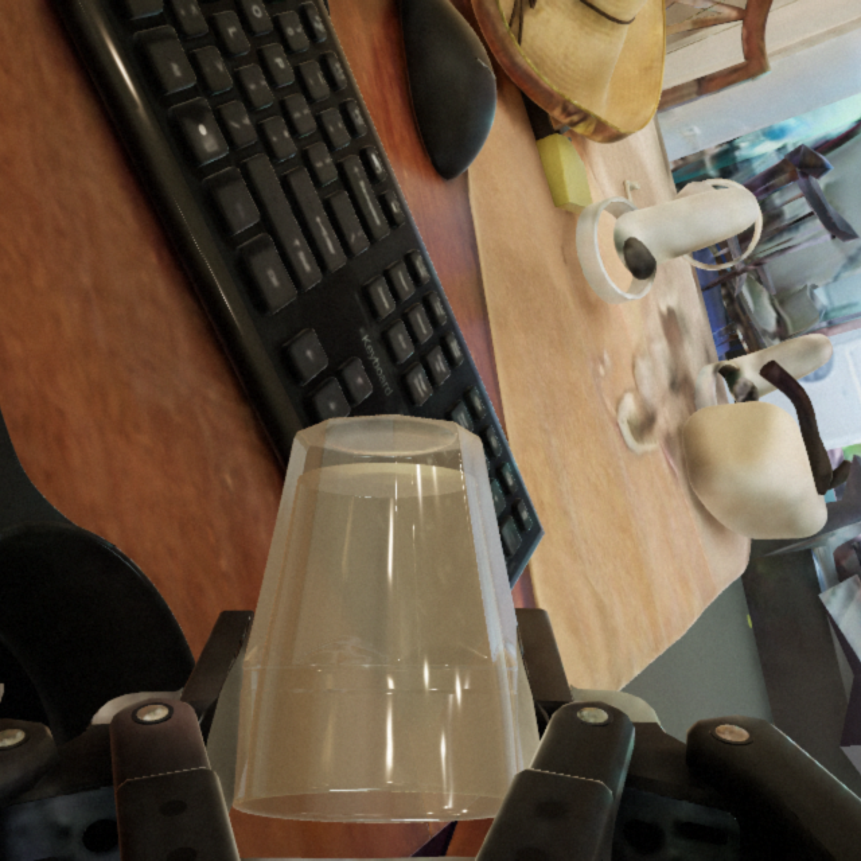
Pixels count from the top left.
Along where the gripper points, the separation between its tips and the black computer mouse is thirty-eight centimetres.
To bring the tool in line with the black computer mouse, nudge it right.
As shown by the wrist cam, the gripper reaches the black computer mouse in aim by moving up.
